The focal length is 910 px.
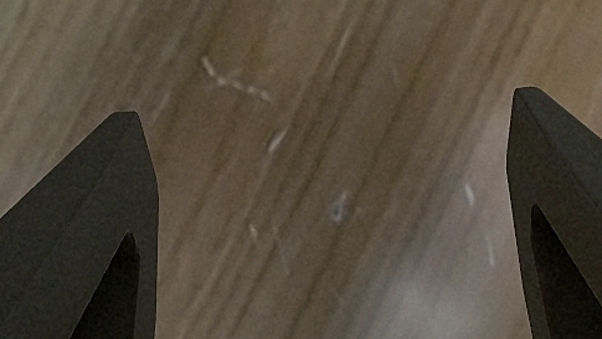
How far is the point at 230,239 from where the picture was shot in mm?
243

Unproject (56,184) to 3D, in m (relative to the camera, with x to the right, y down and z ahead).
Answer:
(-0.024, 0.001, 0.092)

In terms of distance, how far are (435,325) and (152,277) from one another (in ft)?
0.47

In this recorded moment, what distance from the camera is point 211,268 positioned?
0.24 m

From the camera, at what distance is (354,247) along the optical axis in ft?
0.80

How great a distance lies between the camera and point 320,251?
24.3cm

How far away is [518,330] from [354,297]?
4.6 centimetres

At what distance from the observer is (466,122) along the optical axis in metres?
0.24

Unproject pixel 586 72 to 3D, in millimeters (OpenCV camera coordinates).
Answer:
(78, -27, 241)

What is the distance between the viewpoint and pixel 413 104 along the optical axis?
0.795 feet

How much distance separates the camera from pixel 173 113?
0.24m

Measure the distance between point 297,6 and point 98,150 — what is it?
151 millimetres

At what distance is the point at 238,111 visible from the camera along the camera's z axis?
9.58 inches

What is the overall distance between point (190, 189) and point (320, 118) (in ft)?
0.13

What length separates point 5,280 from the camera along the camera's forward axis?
0.247 ft

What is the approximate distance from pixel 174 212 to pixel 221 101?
32mm

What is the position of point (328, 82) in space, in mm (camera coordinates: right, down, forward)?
(7, -23, 243)
